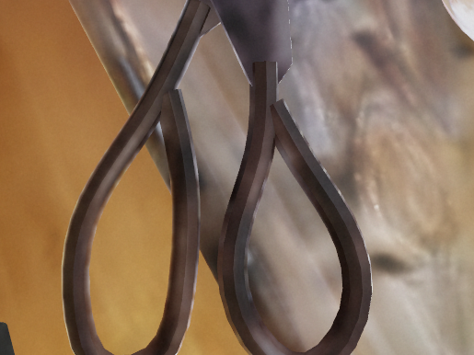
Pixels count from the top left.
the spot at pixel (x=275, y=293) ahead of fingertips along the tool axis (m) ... 0.027
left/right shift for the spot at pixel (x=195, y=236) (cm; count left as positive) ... 1.3
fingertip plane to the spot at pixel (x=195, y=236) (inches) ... 1.1
